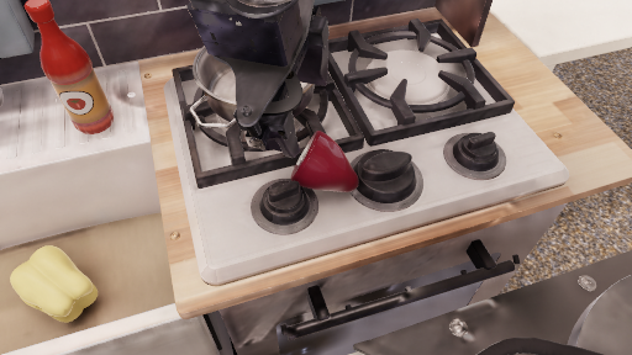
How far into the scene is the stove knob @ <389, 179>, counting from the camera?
The stove knob @ <389, 179> is at a depth of 13in.
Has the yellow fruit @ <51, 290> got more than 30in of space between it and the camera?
Nope
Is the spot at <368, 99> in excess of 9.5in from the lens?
Yep
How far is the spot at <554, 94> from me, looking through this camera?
The camera depth at the spot at <554, 94> is 17in.
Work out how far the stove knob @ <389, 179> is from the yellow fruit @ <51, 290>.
The yellow fruit @ <51, 290> lies at a distance from the stove knob @ <389, 179> of about 11in.
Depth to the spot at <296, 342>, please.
From the look of it, the spot at <296, 342> is 18in from the camera.
